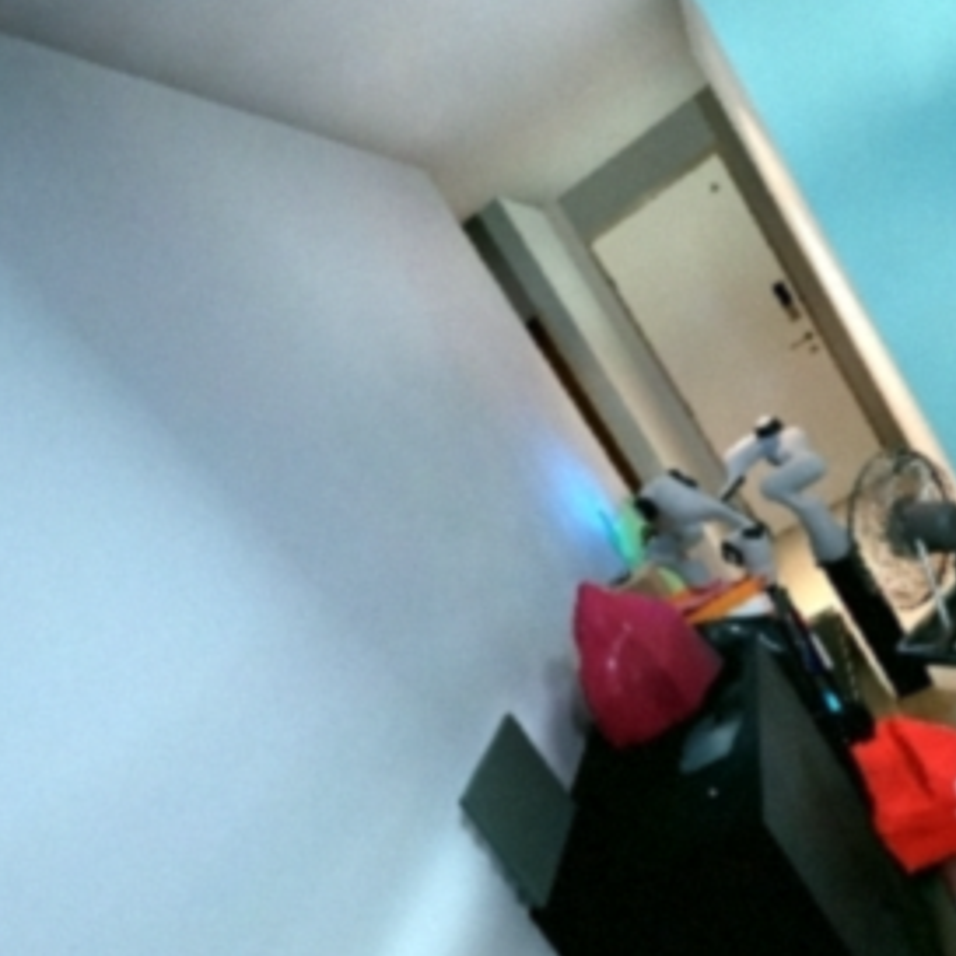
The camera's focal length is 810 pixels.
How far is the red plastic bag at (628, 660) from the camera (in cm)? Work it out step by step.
Physical span ≈ 36.5 cm
Opposite edges: (574, 600), (683, 720)
Apparent span = √((683 − 574)² + (720 − 600)²) = 162 px
Distance from the camera = focal length × physical span / apparent span = 810 × 36.5 / 162 = 182.5 cm
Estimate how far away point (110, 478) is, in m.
1.153
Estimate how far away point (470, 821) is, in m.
1.477
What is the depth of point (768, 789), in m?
1.411
